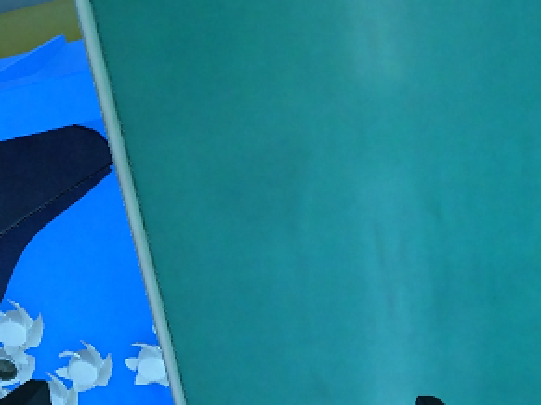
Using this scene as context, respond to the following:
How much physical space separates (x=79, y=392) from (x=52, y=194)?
0.200 m

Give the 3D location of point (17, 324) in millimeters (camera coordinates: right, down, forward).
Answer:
(-192, 93, 542)

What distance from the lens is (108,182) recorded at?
0.508m

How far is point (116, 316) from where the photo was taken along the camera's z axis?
0.558 meters

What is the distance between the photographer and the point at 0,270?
1.748 ft

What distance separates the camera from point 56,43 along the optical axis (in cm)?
44.8

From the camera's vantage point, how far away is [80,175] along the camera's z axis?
0.486 metres

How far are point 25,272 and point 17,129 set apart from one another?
0.853 feet

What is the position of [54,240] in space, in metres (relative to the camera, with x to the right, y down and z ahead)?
(-0.158, 0.028, 0.528)

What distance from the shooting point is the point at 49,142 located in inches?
18.61

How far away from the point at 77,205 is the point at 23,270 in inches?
2.86

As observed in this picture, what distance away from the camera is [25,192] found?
0.469 m

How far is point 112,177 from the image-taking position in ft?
1.659
